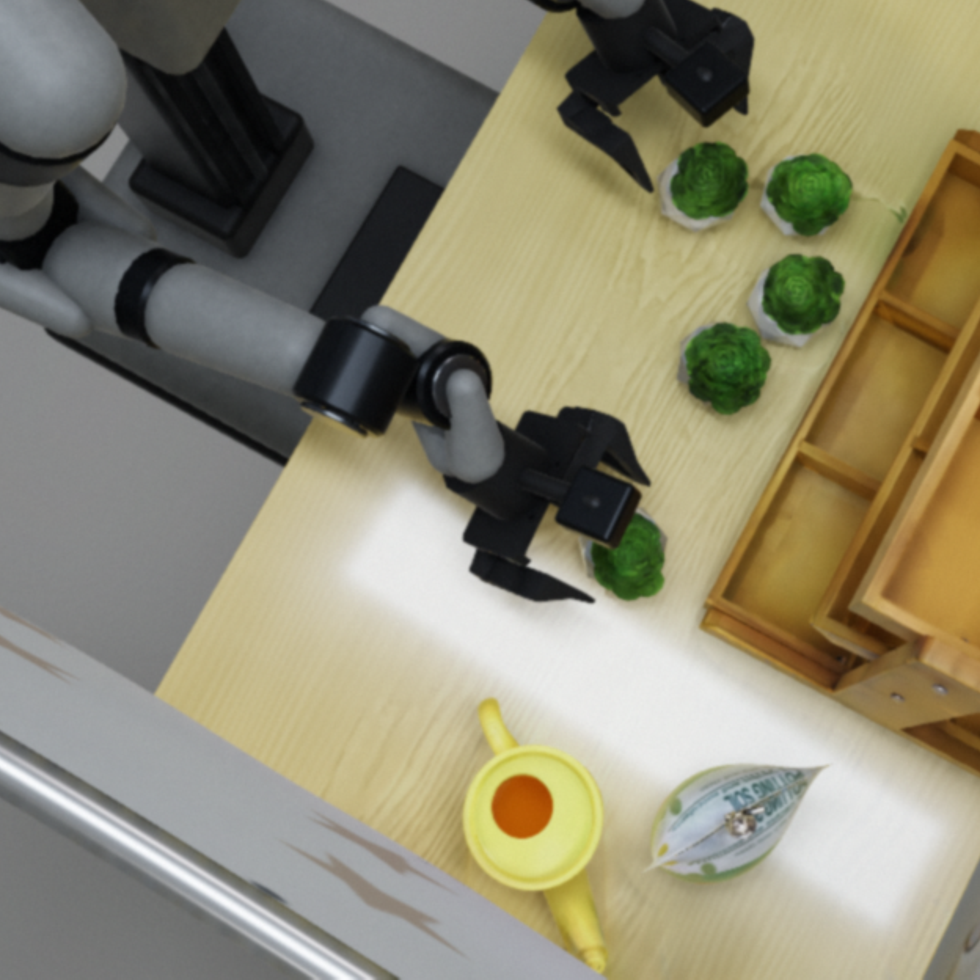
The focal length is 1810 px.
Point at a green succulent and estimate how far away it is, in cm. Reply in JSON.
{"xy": [789, 193], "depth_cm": 138.9}
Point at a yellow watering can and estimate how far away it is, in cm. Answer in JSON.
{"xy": [537, 795], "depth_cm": 134.1}
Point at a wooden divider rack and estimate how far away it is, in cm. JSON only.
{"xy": [922, 572], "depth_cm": 102.8}
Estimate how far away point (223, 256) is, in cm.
197.8
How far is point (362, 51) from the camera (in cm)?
202.7
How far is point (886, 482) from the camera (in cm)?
117.4
